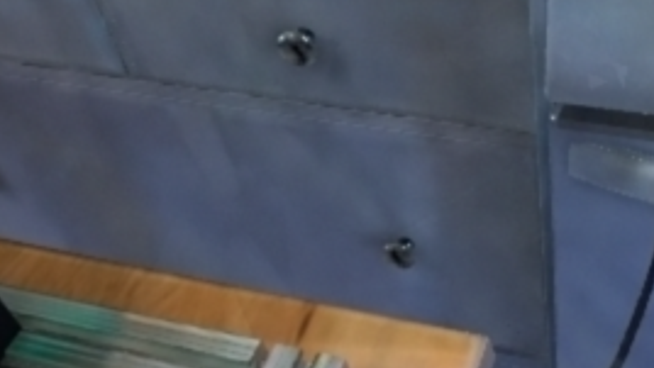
how far is the counter drawer @ <447, 15> from the surface at <162, 181> in real life
Answer: ~39.6 centimeters
If I'm looking through this camera, how far away is the counter drawer @ <447, 15>?
Answer: ~65.2 centimeters
What's the camera's distance to the surface at <408, 69>?
Answer: ~70.5 centimeters
Is the surface at <489, 244> less than 200 centimeters out from the lens?
Answer: yes
How far away does the surface at <162, 181> sit from the point where this was shot?
Answer: ~94.3 centimeters
